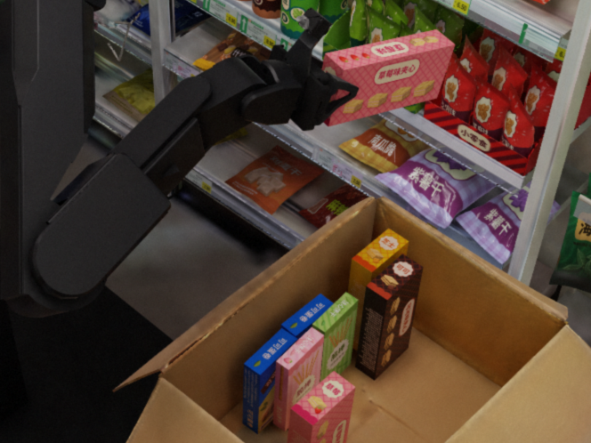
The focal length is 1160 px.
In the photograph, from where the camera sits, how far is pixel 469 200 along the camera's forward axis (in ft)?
6.769

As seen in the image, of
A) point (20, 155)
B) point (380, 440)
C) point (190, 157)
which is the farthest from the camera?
point (380, 440)

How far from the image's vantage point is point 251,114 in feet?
4.465

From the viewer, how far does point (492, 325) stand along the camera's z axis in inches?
68.91

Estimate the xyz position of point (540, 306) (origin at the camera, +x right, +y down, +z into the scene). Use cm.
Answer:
(35.2, 12.2, 165.7)

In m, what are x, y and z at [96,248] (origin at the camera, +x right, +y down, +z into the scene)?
(-0.205, 0.028, 1.203)

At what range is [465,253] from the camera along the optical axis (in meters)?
1.716

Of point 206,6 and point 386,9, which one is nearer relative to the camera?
point 386,9

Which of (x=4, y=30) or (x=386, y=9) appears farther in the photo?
(x=386, y=9)

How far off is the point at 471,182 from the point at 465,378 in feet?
1.326

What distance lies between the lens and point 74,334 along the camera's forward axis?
6.855 feet

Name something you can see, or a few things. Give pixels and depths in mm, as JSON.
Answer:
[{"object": "dark brown wafer box", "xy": [404, 273], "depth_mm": 1703}, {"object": "pink wafer box", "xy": [405, 72], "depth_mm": 1524}]

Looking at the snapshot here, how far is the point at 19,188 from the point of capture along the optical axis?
3.916 feet

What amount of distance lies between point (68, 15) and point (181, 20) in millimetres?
1251

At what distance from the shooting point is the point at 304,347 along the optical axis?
1650 mm

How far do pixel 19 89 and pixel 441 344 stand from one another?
89.2 centimetres

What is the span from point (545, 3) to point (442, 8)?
316 mm

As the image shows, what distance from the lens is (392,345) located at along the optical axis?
1786 millimetres
